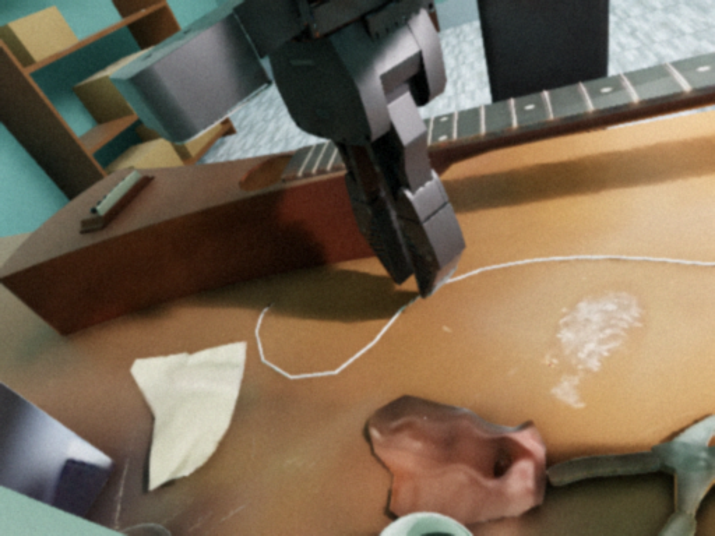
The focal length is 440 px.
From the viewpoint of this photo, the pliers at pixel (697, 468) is 19.8 centimetres away.
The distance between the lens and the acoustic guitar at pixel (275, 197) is 37.6 centimetres.
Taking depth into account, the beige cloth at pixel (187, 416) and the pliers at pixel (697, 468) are 30.9 centimetres apart.
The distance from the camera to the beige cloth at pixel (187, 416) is 32.9 centimetres.
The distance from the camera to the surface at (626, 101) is 28.2 centimetres.
